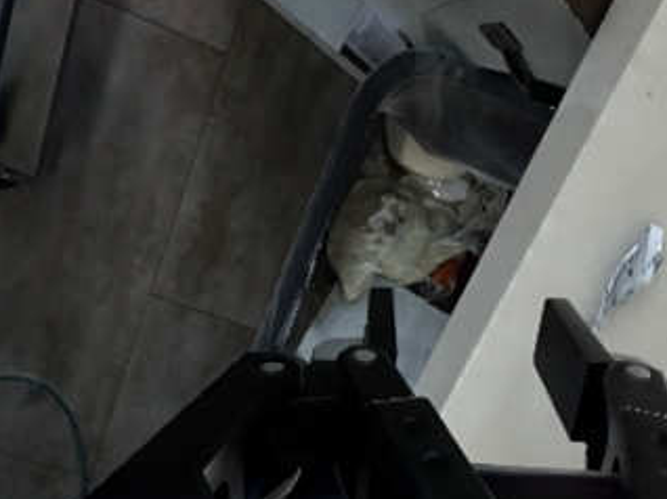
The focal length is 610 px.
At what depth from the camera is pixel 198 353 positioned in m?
1.21

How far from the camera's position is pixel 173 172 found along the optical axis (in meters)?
1.09

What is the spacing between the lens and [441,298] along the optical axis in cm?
84.8

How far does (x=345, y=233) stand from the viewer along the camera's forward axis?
708mm

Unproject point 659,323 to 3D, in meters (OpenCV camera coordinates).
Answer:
(0.130, 0.030, 0.233)

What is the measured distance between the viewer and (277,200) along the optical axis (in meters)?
1.11

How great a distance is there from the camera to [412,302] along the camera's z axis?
0.76 metres

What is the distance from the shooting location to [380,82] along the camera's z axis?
0.51 m

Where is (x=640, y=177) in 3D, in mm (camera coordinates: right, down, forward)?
(111, -25, 213)

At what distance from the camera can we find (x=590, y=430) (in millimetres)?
129
